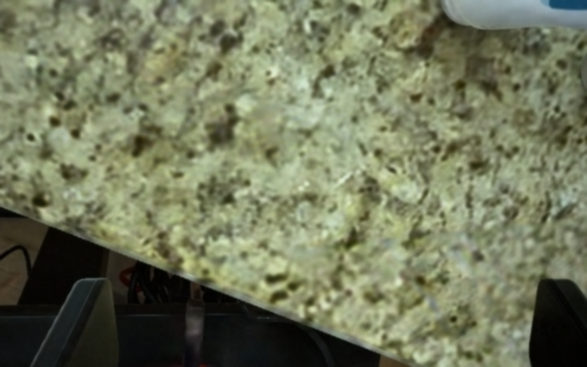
From the lens, the point at <516, 16> is about 284 mm away.
In the depth comparison of the point at <580, 23> and the point at <110, 344>, the closer one is the point at <110, 344>.
Between the point at <112, 366> and the point at <67, 339>, the lens is nearest to the point at <67, 339>.
The depth of the point at <96, 336> is 120 mm.
Measured from the camera, the point at <457, 18> is 361 mm away.
The Euclidean distance from the point at <580, 23> to the point at <112, 366> measures 205 mm.
Between the point at <457, 18> and the point at <67, 339>, the distance is 307 mm.
